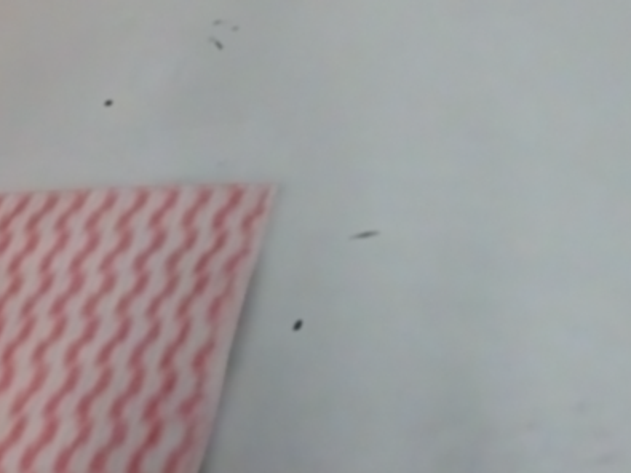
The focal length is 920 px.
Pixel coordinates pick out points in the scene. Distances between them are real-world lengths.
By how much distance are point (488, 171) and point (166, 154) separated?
0.534 ft

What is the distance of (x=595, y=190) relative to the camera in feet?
1.236

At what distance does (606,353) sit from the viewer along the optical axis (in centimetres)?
32.9

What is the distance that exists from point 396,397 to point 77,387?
13.4 cm

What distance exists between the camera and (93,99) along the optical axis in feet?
1.668

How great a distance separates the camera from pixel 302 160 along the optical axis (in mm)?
436

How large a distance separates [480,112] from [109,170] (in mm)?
185

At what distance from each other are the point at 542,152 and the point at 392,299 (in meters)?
0.097

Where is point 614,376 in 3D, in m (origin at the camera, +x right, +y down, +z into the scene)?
(0.109, 0.051, 0.323)

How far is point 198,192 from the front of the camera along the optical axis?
43.9 centimetres

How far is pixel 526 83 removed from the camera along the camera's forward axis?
42.7cm

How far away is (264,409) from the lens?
358 mm

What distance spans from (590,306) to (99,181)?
24.9 cm

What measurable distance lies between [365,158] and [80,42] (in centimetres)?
21.0

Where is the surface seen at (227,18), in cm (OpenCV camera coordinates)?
(-4.8, -12.2, 52.2)

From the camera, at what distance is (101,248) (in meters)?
0.433

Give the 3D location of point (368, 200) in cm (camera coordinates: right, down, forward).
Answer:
(2.4, -1.6, 40.9)

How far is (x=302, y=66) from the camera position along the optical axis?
47.9cm
